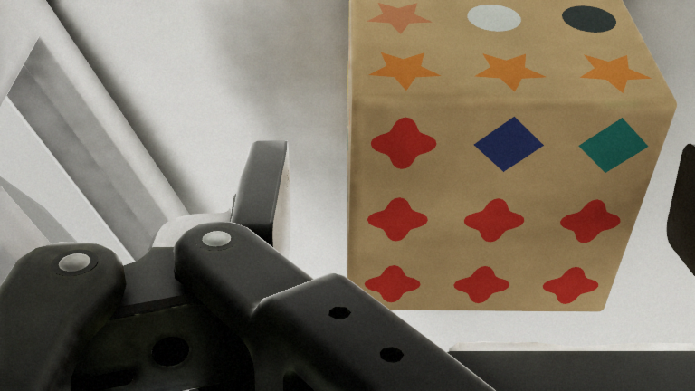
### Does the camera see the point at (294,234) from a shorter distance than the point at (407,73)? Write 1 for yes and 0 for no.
0

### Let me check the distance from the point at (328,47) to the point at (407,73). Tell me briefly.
I'd say 2.3 inches.

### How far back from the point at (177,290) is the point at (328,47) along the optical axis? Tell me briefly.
3.5 inches more distance.

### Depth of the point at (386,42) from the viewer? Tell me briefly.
Its depth is about 6.0 inches.

